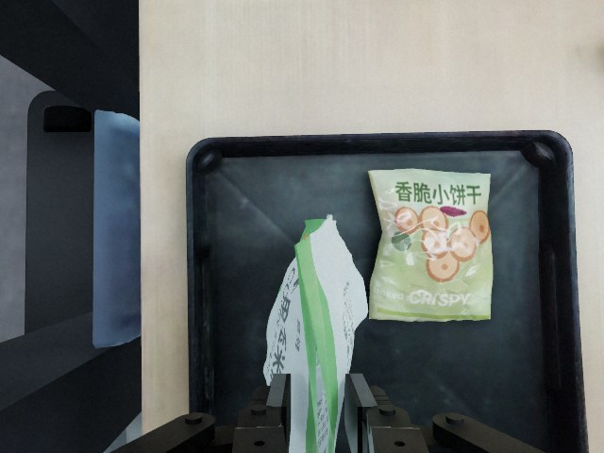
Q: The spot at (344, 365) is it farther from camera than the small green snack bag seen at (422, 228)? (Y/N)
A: N
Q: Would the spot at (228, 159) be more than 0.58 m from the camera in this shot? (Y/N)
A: N
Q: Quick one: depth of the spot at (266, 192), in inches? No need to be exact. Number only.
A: 13
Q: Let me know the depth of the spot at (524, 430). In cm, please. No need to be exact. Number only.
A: 33
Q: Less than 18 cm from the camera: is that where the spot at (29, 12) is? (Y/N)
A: N
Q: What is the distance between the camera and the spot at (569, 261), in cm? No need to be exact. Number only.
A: 30
